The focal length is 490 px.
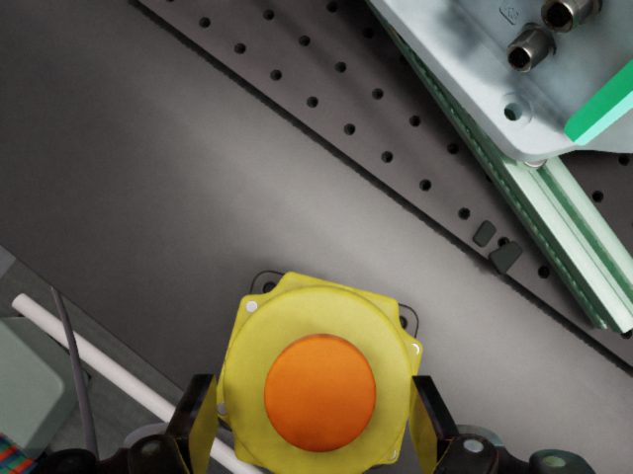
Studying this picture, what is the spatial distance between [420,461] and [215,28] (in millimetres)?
239

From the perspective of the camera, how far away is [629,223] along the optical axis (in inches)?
10.19

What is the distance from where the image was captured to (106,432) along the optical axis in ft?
3.493

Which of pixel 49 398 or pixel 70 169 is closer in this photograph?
pixel 70 169

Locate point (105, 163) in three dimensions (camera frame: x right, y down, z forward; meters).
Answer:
(-0.118, -0.041, 0.275)

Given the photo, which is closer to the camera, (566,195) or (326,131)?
(566,195)

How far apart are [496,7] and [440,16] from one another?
0.028m

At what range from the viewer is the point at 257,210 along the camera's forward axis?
272 mm

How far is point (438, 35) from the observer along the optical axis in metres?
0.225

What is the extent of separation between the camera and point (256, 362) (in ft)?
0.649

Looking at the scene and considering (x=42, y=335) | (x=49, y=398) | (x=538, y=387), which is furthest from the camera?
(x=42, y=335)

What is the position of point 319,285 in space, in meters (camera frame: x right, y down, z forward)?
(0.001, 0.021, 0.209)

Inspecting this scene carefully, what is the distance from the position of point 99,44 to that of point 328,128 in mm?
144

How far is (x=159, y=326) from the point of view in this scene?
26.3 cm

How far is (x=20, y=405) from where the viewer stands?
0.942m

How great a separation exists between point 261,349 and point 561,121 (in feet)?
0.542

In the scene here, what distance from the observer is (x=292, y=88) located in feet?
0.882

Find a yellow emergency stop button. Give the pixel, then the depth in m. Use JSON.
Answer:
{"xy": [321, 389], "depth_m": 0.168}
